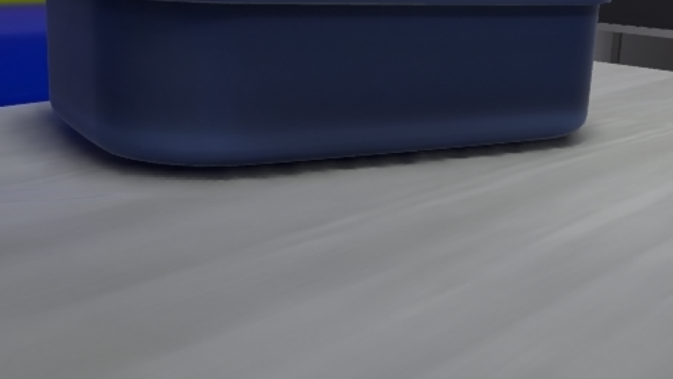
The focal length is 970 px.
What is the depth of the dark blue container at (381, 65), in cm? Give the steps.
Real size ≈ 23.3 cm
Edges: (47, 62), (591, 76)
Size in the image = √((591 - 47)² + (76 - 62)²) = 544 px
Distance = focal length · real size / size in the image = 970 · 23.3 / 544 = 41.5 cm
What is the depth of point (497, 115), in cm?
41.5
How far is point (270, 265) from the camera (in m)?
0.271
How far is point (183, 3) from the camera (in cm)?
33.9
